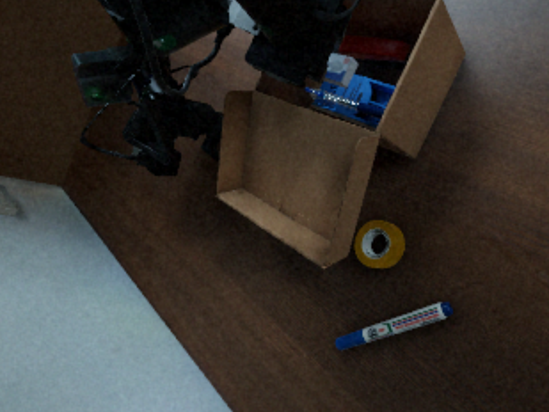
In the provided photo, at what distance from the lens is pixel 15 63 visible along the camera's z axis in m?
0.871

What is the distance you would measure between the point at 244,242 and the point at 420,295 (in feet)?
0.914

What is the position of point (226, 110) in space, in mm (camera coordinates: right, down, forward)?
(-52, -115, 453)

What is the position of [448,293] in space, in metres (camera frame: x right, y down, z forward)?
(0.185, 0.092, 0.359)

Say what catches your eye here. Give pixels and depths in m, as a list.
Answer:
- yellow tape roll [361, 237]: 0.415 m

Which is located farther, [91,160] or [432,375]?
[91,160]

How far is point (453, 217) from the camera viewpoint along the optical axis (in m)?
0.368

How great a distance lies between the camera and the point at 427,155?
40.0 centimetres

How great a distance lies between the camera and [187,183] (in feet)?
2.253

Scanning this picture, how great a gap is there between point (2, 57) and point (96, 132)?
219 millimetres

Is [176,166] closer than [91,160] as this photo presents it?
Yes

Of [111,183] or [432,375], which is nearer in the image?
[432,375]

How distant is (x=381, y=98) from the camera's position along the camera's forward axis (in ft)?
1.443

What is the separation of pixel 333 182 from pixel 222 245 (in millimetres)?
269

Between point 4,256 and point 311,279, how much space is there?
20.34 inches

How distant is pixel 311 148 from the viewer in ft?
1.320

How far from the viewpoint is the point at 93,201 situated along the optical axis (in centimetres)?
91.1

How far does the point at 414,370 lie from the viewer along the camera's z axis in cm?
36.8
